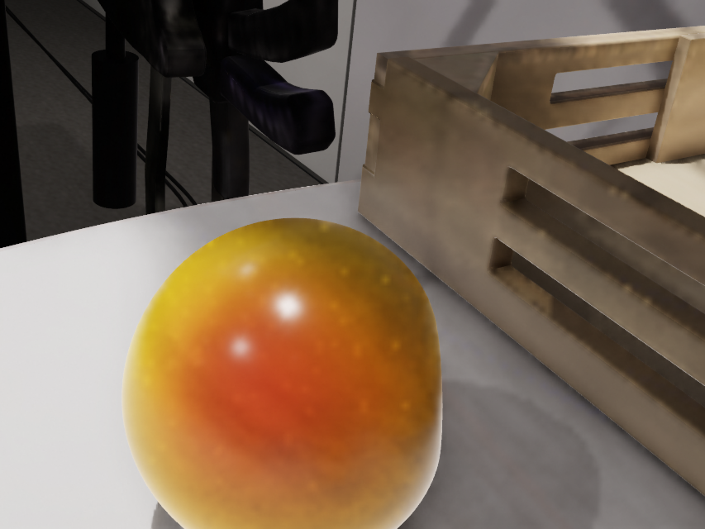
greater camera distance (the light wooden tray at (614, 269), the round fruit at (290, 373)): The light wooden tray.
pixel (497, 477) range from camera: 0.186 metres.
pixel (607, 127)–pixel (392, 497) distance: 1.253 metres.
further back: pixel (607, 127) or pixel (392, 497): Pixel (607, 127).
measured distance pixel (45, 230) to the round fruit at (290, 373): 1.704 metres.
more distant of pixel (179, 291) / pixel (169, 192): Pixel (169, 192).
